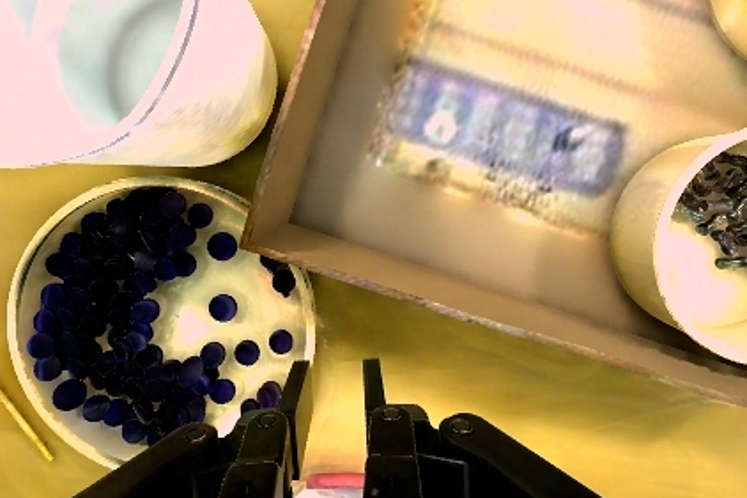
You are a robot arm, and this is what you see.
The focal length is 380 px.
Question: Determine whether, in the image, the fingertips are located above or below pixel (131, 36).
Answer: Below.

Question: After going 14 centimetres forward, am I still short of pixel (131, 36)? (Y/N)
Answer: N.

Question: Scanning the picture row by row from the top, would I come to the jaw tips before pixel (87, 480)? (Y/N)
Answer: Y.

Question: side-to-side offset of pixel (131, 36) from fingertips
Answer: Left: 13.1 centimetres.

